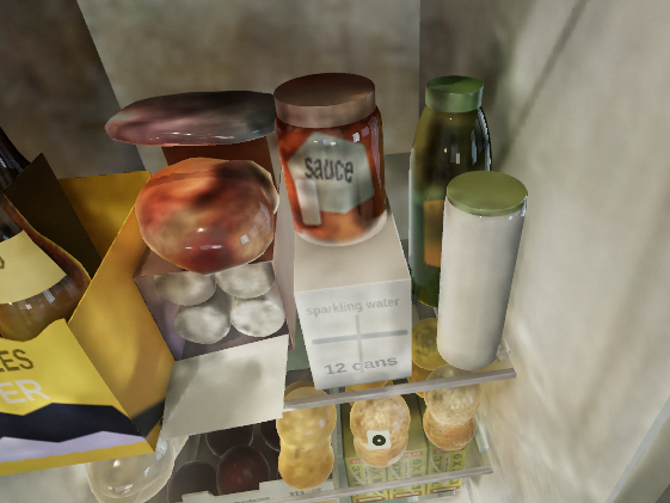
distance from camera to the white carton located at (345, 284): 31.2 centimeters
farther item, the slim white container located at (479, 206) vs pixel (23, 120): pixel (23, 120)
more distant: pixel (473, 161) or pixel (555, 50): pixel (473, 161)
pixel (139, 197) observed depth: 35.5 centimeters
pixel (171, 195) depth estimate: 33.4 centimeters
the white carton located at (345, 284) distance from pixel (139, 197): 17.1 centimeters
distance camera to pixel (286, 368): 39.6 centimeters
